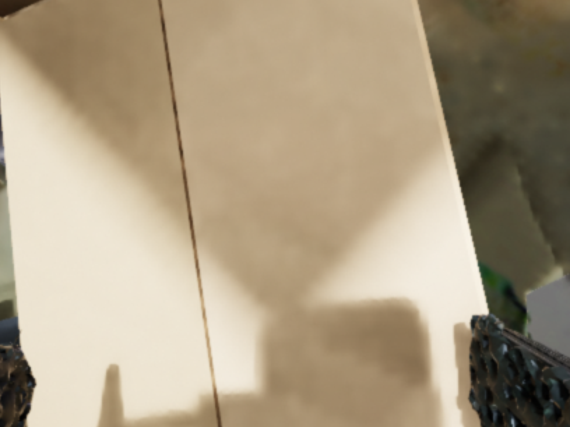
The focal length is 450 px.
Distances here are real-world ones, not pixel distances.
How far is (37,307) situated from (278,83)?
0.11 metres

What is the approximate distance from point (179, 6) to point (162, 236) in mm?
71

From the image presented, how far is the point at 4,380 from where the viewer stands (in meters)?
0.09

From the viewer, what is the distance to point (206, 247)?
0.13 meters

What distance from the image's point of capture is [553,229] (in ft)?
1.09

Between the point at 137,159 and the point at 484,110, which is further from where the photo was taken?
the point at 484,110

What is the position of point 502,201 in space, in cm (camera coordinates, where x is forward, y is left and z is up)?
(34.3, -16.3, 1.0)

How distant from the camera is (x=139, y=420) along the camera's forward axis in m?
0.14

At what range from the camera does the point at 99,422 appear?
145 millimetres

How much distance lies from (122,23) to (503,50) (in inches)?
11.95

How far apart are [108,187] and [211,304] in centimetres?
5.1

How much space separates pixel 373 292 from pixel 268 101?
0.06m

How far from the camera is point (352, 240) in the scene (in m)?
0.12

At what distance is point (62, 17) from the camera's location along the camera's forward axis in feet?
0.49

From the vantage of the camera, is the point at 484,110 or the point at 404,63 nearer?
the point at 404,63

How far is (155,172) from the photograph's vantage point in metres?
0.14

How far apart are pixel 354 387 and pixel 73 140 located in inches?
4.57

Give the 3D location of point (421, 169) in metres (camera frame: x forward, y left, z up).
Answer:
(0.111, -0.033, 0.011)

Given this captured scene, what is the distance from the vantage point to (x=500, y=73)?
34.1 cm

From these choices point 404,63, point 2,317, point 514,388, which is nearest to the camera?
point 514,388

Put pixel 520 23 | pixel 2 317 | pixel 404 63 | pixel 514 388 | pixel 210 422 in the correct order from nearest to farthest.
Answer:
pixel 514 388 → pixel 404 63 → pixel 210 422 → pixel 520 23 → pixel 2 317

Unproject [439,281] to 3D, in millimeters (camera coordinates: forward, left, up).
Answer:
(110, -37, -16)

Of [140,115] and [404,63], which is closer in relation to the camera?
[404,63]
